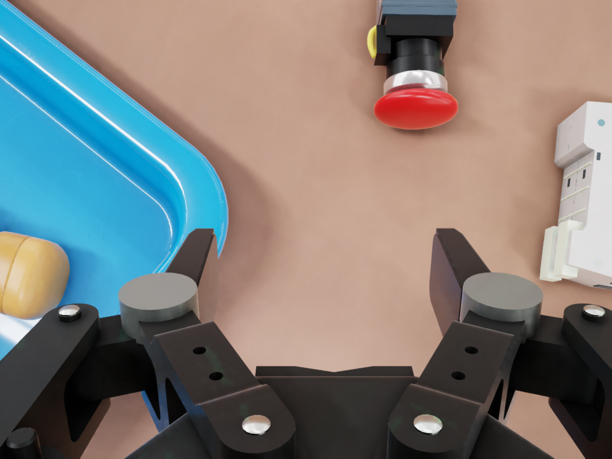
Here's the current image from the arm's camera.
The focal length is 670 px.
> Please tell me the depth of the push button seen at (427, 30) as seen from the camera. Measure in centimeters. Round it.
30
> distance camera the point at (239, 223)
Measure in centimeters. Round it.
33
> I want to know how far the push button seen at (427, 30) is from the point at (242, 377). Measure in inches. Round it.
9
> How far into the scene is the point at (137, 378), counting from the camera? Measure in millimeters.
152
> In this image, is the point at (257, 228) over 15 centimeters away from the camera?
yes
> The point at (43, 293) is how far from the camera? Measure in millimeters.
295
